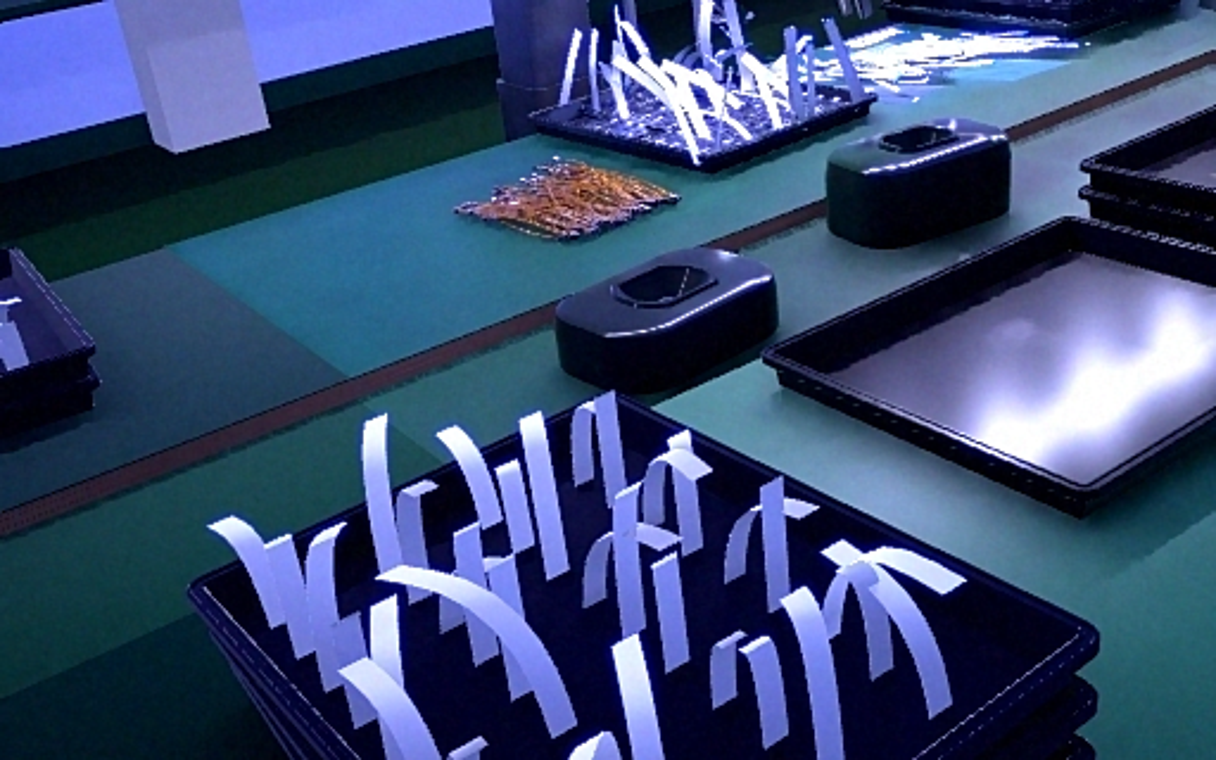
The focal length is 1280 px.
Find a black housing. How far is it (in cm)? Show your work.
Location: (661, 328)
Endpoints: (562, 368), (774, 273)
Span in the image = sqrt((774 - 562)**2 + (368 - 273)**2) = 232 px
Physical span ~ 22.6 cm
Depth = focal length * physical span / span in the image = 1280 * 22.6 / 232 = 124.7 cm
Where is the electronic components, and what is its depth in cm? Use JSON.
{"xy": [758, 115], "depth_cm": 183.2}
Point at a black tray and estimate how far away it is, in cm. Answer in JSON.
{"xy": [545, 119], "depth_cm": 191.4}
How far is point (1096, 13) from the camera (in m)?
2.070
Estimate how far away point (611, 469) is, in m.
0.848
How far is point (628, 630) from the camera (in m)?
0.730
